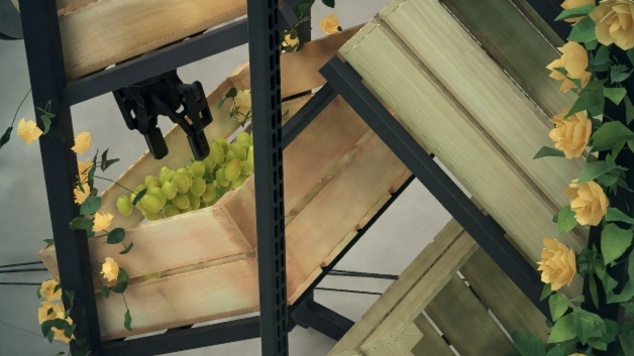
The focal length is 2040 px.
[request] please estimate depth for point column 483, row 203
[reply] 6.5 feet.
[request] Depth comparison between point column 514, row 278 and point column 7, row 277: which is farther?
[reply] Point column 7, row 277.
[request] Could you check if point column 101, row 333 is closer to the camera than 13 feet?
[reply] Yes.
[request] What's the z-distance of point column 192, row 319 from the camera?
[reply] 7.9 feet.
